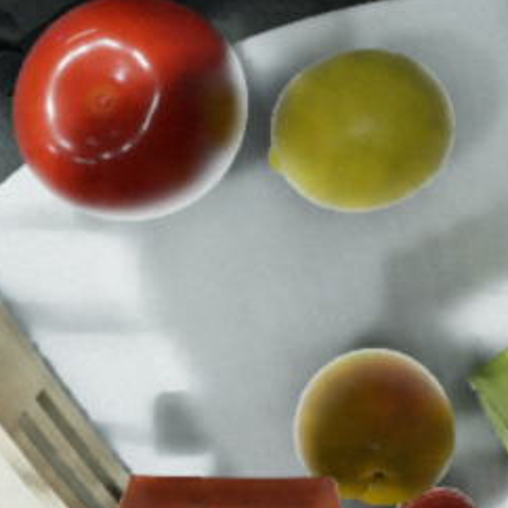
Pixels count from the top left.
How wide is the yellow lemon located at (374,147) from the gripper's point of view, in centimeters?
About 5.8 cm
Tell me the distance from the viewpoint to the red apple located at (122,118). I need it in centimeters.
About 14.6 cm
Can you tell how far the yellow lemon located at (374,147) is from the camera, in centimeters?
About 16.2 cm
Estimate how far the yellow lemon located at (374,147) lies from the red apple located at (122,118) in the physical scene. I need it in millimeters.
About 72 mm
